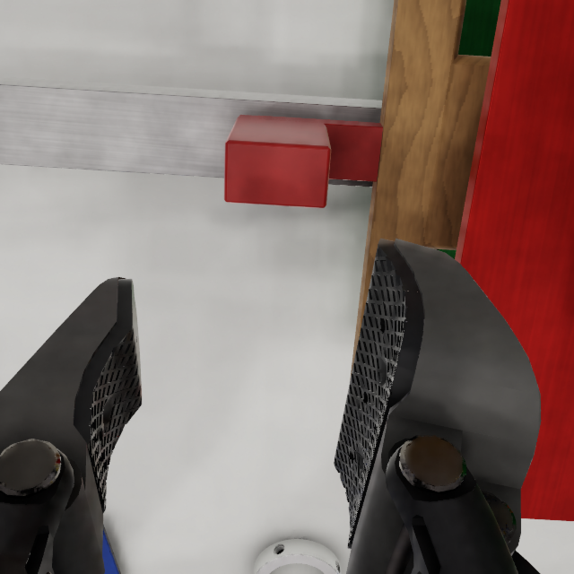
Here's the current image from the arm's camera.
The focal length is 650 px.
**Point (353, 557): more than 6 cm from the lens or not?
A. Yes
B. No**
A

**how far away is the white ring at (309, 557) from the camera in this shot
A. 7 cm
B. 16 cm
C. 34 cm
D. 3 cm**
C

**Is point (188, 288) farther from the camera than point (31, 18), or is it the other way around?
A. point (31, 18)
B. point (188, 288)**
B

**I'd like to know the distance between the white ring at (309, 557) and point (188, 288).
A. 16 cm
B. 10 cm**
A

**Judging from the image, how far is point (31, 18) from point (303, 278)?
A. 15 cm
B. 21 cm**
A

